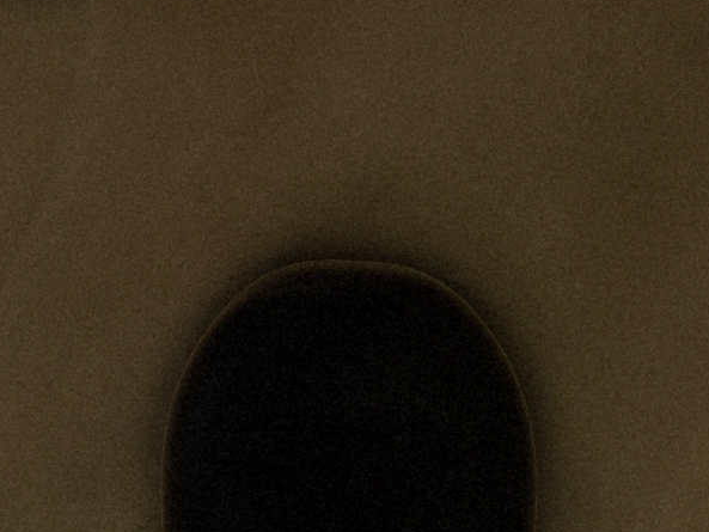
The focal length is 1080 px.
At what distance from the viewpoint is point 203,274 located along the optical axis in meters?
0.188

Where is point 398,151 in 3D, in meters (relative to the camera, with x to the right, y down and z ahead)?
(0.008, -0.020, 0.187)

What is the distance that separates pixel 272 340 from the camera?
0.543ft

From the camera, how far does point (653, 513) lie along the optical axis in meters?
0.197

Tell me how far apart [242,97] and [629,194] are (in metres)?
0.069

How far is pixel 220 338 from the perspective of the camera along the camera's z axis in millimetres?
170

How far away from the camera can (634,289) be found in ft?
0.630

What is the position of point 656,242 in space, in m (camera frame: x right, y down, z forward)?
(0.053, -0.004, 0.191)

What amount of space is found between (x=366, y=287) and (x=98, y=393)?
5.5 centimetres

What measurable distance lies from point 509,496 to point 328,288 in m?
0.043

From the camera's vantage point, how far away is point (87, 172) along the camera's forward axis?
18.5cm

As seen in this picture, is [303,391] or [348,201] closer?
[303,391]

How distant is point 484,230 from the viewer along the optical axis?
0.621 feet

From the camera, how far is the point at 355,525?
0.528 ft

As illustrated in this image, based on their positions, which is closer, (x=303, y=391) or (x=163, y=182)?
(x=303, y=391)

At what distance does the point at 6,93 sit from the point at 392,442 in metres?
0.088

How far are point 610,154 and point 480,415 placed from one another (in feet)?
0.176

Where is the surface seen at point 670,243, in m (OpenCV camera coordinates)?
(0.056, -0.004, 0.191)

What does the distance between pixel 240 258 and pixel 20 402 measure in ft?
0.154

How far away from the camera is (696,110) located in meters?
0.189

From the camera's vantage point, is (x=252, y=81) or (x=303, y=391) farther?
(x=252, y=81)
